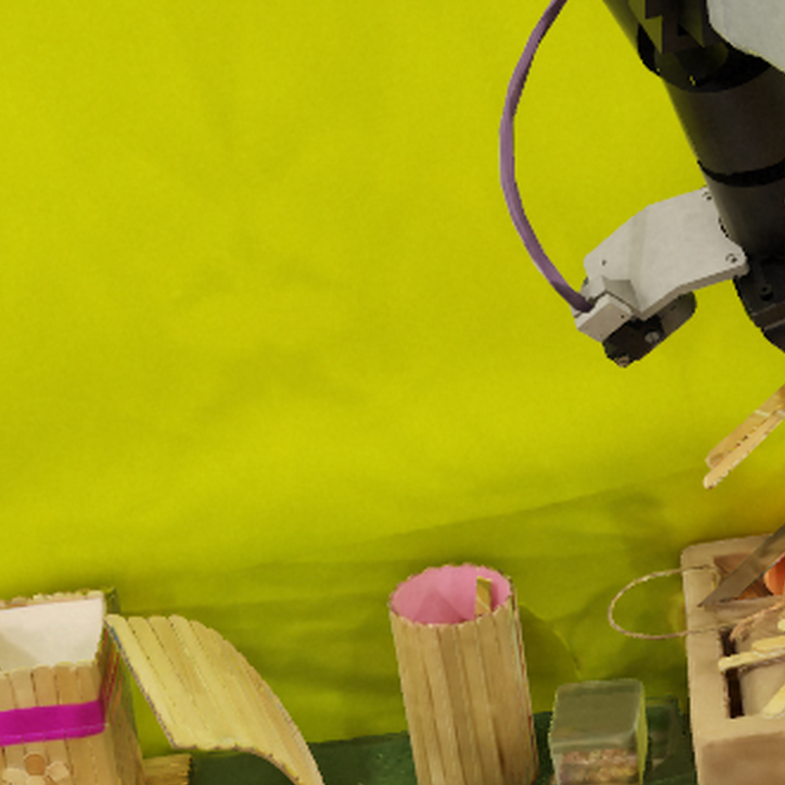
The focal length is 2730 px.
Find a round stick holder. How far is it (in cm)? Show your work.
Location: (489, 691)
Endpoints: (403, 697), (525, 676)
Size in the image = sqrt((525 - 403)^2 + (697 - 676)^2) = 124 px
Physical size ≈ 6.2 cm
Distance from the camera = focal length * physical size / size in the image = 2730 * 6.2 / 124 = 136.5 cm
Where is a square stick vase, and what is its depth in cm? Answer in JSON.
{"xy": [69, 724], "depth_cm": 133.7}
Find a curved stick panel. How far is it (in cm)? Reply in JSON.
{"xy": [198, 703], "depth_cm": 120.2}
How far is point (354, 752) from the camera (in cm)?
144.8
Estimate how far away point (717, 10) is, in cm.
102.6
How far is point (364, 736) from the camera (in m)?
1.46
